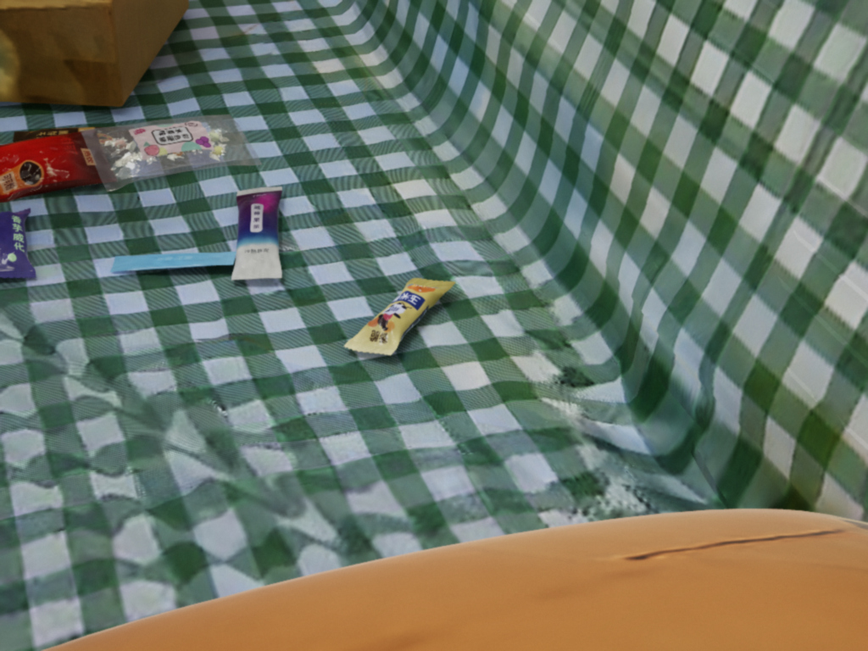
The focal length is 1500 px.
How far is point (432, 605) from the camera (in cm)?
63.7
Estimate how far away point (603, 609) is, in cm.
60.7
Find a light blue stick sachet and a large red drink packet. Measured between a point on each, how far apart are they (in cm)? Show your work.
Light blue stick sachet: pixel (227, 259), depth ~ 120.6 cm
Large red drink packet: pixel (75, 168), depth ~ 132.5 cm
Offset in the image plane ~ 17.4 cm
Depth offset = 132.5 - 120.6 = 11.9 cm
Total distance = sqrt(offset in the image plane**2 + depth offset**2) = sqrt(17.4**2 + 11.9**2) = 21.1 cm
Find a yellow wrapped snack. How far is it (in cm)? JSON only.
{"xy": [390, 330], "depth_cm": 111.0}
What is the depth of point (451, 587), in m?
0.657
